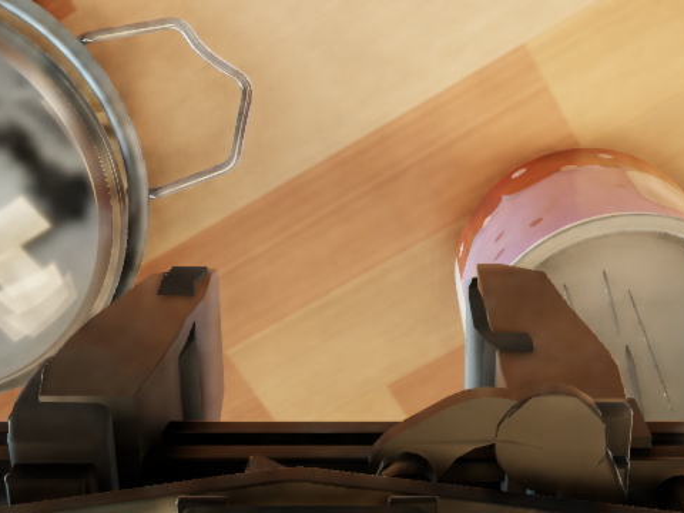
What is the separation between the fingertips and the spot at pixel (225,395), in centimetres?
10.8 cm away.
distance left right from fingers to the spot at pixel (394,22), in centimetres?
That's 0.7 cm to the right.
How far do the fingertips need to slide left or right to match up with the spot at pixel (46,153), in centimetres?
From here, 6.2 cm to the left.
wrist camera vertical offset from the gripper axis to the spot at pixel (46,153)
(in centimetres)
2.0 cm up in the tool frame.
